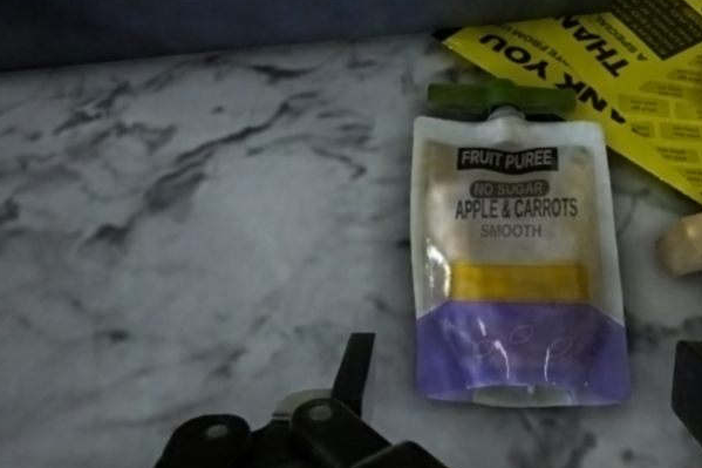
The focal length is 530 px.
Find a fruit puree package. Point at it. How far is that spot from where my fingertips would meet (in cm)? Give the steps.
Where the fingertips would meet: at (516, 348), depth ≈ 16.5 cm
Fruit puree package: at (477, 184), depth ≈ 19.4 cm
Forward = object depth − fingertip depth = 19.4 − 16.5 = 2.9 cm
Right of the fingertips ≈ -0.9 cm
Down from the fingertips ≈ -5.0 cm
Straight-line distance = √(forward² + right² + down²) = √(2.9² + (-0.9)² + (-5.0)²) = 5.8 cm
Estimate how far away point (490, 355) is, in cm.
16.1
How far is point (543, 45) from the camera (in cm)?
25.2
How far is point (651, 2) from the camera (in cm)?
27.0
